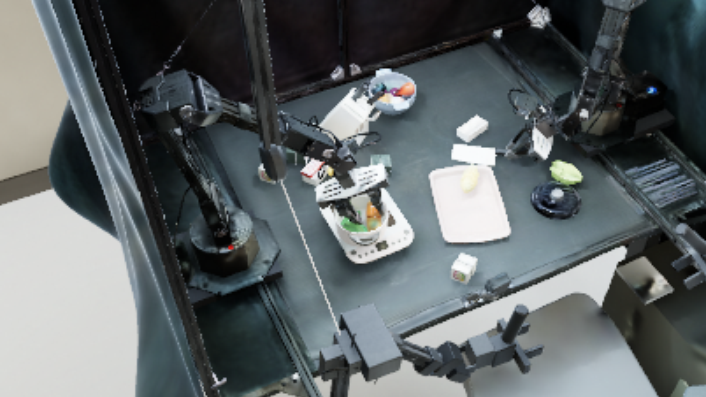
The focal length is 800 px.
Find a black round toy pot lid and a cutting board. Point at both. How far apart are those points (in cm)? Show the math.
Black round toy pot lid: pixel (564, 201), depth ≈ 180.7 cm
Cutting board: pixel (462, 215), depth ≈ 178.6 cm
Difference across the image ≈ 23.3 cm
Depth difference = 180.7 - 178.6 = 2.1 cm
Distance = √(difference across the image² + depth difference²) = √(23.3² + 2.1²) = 23.4 cm
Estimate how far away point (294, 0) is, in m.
1.85
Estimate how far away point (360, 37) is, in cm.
202.4
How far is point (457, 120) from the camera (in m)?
2.00
